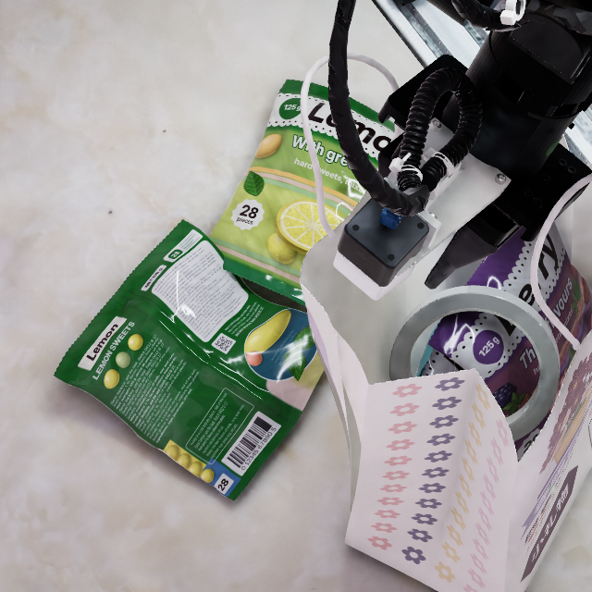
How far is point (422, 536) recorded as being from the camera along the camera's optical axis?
1.25m

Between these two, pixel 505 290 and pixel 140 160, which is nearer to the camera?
pixel 505 290

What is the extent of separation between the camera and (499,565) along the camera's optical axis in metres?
1.18

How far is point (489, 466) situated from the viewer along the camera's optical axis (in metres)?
1.09

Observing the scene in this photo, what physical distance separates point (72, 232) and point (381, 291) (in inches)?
18.34

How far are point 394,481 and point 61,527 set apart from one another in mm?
258

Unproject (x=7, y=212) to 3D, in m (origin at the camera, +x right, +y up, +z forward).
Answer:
(-0.202, 0.059, 1.421)

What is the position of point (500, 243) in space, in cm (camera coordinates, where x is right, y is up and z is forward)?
(10.4, 2.7, 103.1)

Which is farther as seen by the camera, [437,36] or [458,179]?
[437,36]

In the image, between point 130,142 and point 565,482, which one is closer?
point 565,482

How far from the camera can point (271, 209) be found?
1371 millimetres

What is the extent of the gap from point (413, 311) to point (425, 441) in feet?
0.29

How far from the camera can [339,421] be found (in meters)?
1.33

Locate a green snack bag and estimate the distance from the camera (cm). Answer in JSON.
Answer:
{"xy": [237, 368], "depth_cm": 132.6}

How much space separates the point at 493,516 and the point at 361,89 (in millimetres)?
413

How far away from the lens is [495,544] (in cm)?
115.9

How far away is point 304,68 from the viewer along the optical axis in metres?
1.45

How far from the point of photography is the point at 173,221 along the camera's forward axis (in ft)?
4.62
